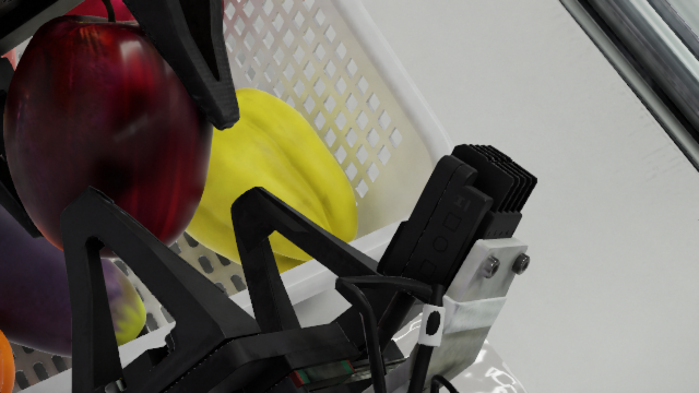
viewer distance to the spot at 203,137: 59 centimeters
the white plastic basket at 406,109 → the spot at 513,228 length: 23 centimeters
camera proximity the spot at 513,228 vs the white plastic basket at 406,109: the spot at 513,228
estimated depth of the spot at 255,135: 78 centimeters
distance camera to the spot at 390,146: 79 centimeters
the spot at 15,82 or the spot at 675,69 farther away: the spot at 675,69
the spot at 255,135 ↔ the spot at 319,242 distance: 16 centimeters
